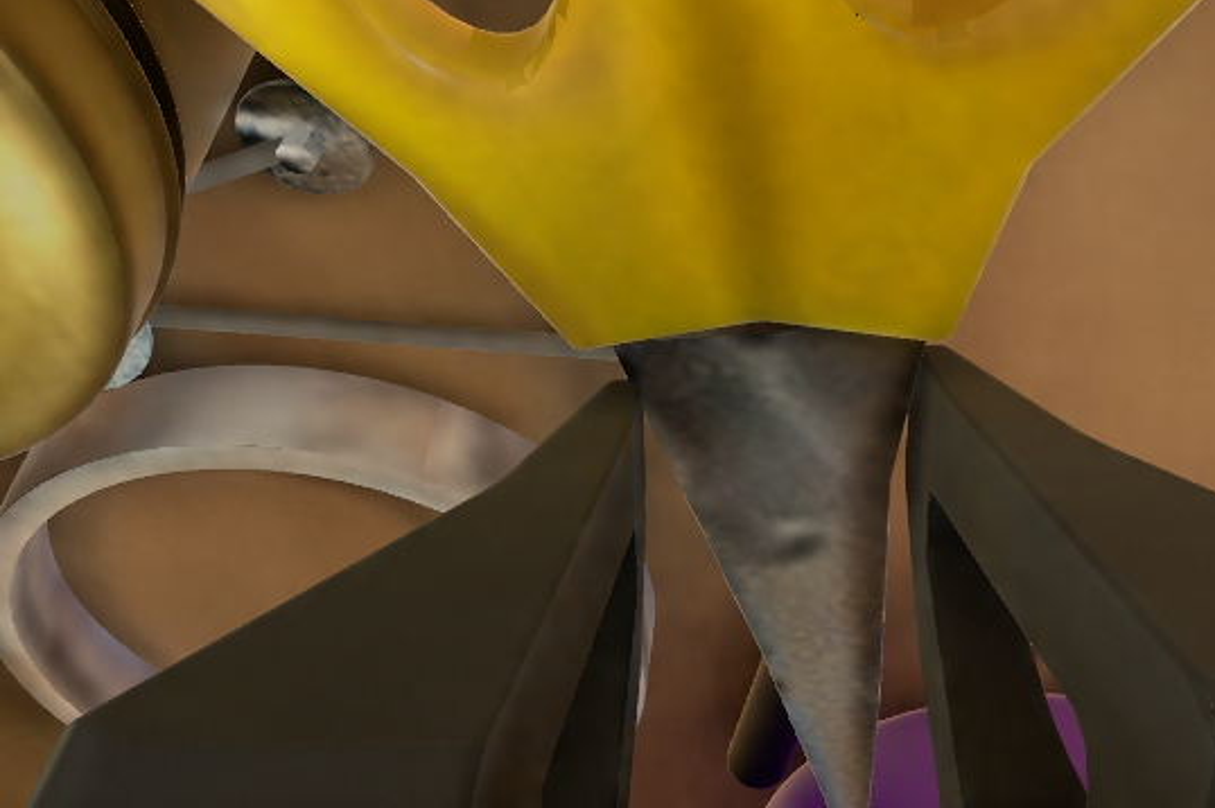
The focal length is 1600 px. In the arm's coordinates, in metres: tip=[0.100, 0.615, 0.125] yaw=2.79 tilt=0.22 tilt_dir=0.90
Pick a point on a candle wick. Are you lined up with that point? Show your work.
Candle wick: at (407, 330)
Spot straight below the gripper: (794, 123)
Gap right in the image: about -0.047 m
Gap up in the image: about -0.032 m
Image right, in the arm's axes = (cos(yaw), sin(yaw)) = (cos(2.79), sin(2.79)) = (-0.939, 0.344)
Image up, in the arm's axes = (-sin(yaw), cos(yaw)) = (-0.344, -0.939)
Move = gap right * image right + gap up * image up = -0.047 * (-0.939, 0.344) + (-0.032) * (-0.344, -0.939) = (0.055, 0.014) m
New position = tip + move = (0.100, 0.615) + (0.055, 0.014) = (0.155, 0.629) m
Distance to move = sqrt(0.055^2 + 0.014^2) = 0.057 m
Lined up (within 0.02 m)? 0.057 >= 0.02, so no
